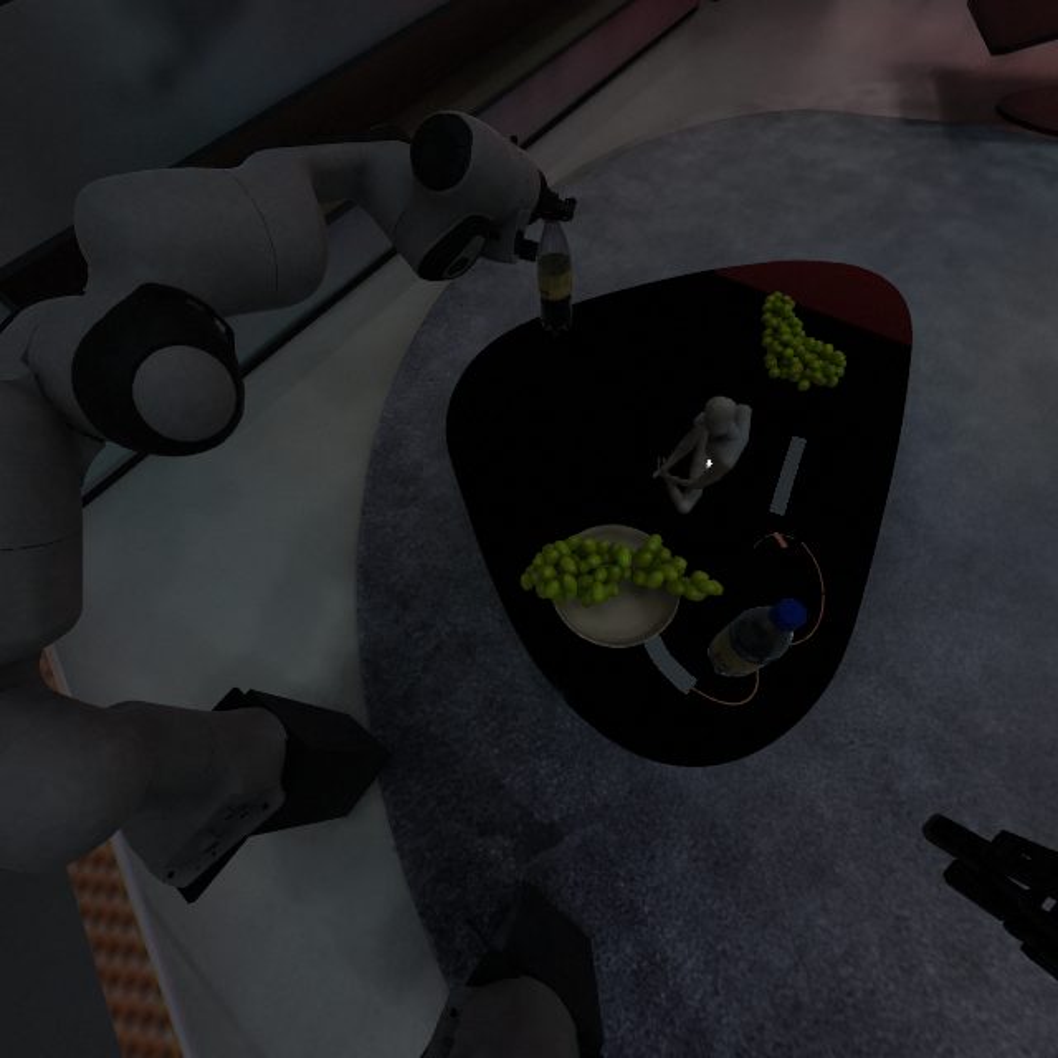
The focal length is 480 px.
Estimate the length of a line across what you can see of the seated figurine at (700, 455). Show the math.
True size: about 18.9 cm
Edges: (668, 492), (747, 405)
Apparent size = sqrt((747 - 668)^2 + (492 - 405)^2) = 118 px
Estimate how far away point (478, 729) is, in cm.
104.1
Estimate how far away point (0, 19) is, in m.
0.86
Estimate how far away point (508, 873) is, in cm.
92.3
